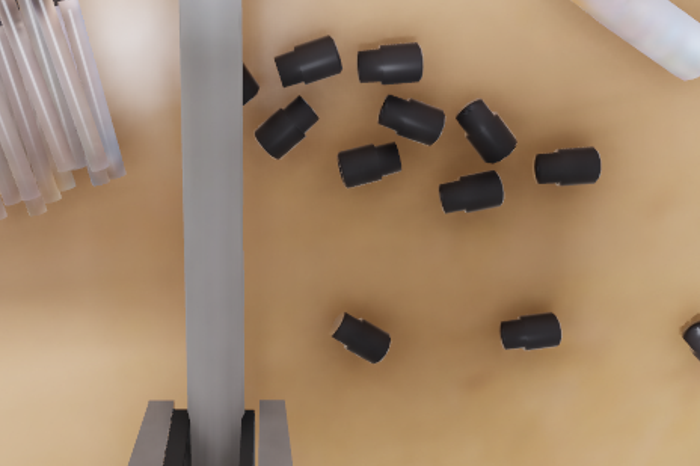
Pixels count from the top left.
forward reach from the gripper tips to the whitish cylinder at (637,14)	5.4 centimetres
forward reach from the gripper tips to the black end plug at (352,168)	5.2 centimetres
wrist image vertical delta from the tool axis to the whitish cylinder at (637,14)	up: 5.9 centimetres
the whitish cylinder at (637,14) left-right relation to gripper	right
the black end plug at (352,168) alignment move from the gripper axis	right: 2.6 centimetres; up: 2.8 centimetres
